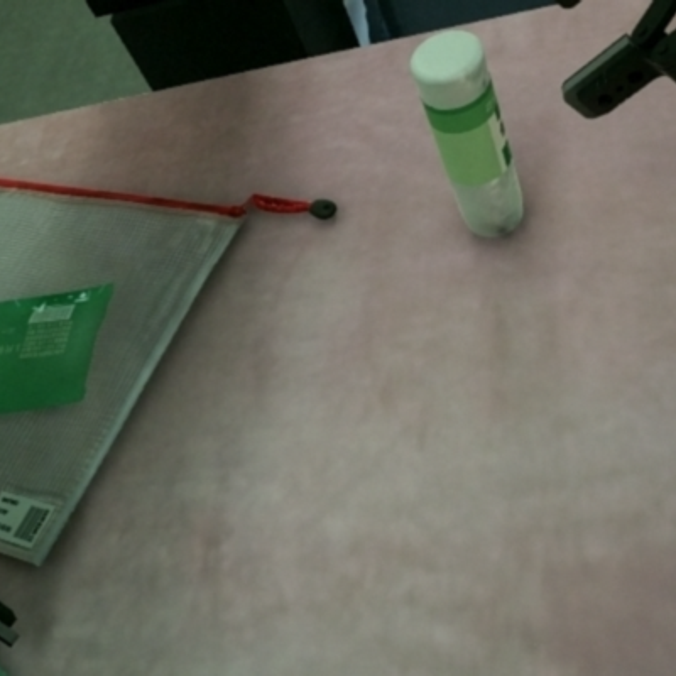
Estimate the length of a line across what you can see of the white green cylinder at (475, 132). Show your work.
Physical size: about 3.4 cm
Opposite edges: (437, 145), (503, 124)
Apparent size = sqrt((503 - 437)^2 + (145 - 124)^2) = 69 px
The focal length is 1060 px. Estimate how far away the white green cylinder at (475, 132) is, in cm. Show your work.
Distance = focal length * physical size / apparent size = 1060 * 3.4 / 69 = 52.2 cm
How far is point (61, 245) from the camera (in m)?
0.68
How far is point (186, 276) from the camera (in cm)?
62.3
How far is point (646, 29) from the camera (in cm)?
42.8
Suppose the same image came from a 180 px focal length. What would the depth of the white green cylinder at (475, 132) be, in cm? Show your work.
Distance = focal length * physical size / apparent size = 180 * 3.4 / 69 = 8.9 cm
